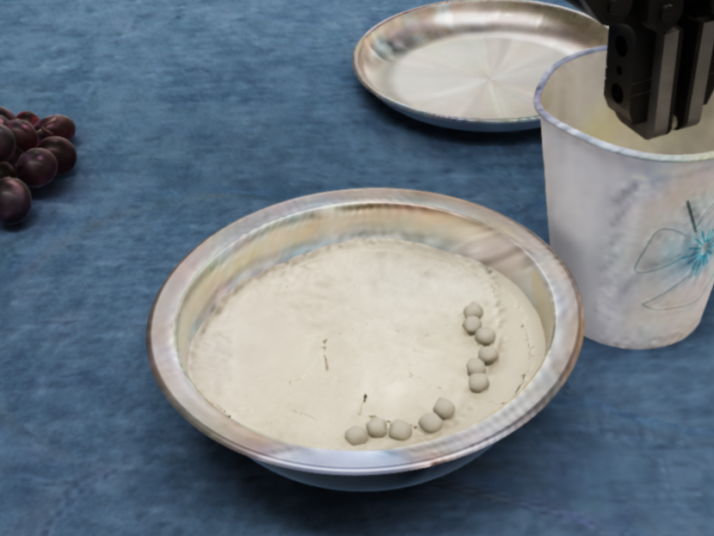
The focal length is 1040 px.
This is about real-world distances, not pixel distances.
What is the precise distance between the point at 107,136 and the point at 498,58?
0.21 m

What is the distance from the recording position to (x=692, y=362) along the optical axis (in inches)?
13.94

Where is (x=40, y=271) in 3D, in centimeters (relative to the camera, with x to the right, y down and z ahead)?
(-12.7, 0.1, 41.4)

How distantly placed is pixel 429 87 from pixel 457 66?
2.7cm

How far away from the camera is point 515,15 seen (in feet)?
1.87

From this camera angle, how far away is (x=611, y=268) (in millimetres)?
340

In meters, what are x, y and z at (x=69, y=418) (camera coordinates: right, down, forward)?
(-0.096, 0.050, 0.347)

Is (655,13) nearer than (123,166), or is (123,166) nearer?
(655,13)

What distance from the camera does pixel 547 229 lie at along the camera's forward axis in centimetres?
42.1

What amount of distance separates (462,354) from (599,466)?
0.180ft

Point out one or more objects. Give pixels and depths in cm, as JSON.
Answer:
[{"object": "dark red grapes", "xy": [30, 139], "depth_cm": 45.9}, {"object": "metal bowl", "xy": [193, 311], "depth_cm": 34.3}]

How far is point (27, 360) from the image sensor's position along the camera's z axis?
0.37 meters

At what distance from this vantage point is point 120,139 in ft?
1.63

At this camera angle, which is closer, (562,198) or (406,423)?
(406,423)

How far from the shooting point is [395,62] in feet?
1.79

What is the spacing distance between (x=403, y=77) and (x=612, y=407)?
0.815 ft

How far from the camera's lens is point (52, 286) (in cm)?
40.6

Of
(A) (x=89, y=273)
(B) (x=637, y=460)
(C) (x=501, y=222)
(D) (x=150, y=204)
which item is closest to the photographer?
(B) (x=637, y=460)
